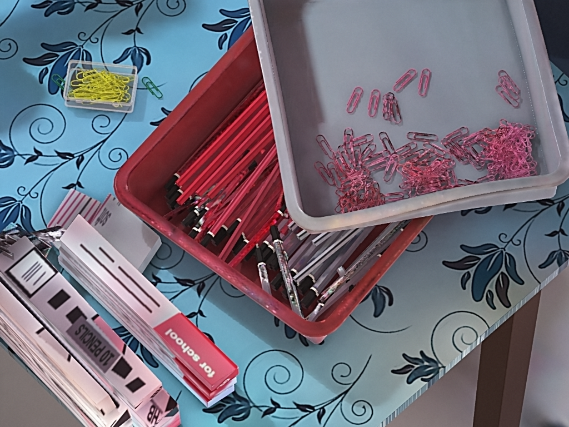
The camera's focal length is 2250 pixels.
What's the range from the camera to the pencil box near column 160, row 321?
About 6.7 ft from the camera.
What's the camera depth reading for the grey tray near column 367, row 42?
About 7.0 ft.
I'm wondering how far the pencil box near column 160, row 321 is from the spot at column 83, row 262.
roughly 0.3 ft
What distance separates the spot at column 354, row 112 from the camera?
It's roughly 6.9 ft from the lens.
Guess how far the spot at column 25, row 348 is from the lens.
Roughly 6.7 ft.
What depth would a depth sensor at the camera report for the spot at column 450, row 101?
It's about 6.9 ft away.
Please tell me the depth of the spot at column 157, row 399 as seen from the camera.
It's about 6.6 ft away.
